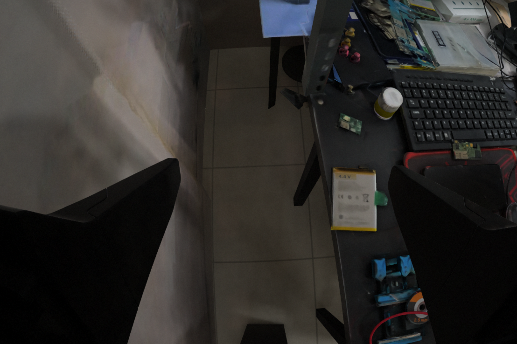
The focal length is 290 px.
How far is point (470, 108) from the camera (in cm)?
42.4
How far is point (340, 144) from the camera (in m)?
0.419
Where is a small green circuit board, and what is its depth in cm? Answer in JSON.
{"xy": [464, 151], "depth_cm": 39.4}
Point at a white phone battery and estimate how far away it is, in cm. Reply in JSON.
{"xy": [361, 209], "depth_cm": 38.2}
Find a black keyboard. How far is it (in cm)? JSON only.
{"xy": [426, 113], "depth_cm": 41.4}
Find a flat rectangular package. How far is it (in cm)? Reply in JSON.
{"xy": [456, 58], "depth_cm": 45.3}
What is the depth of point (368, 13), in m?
0.477
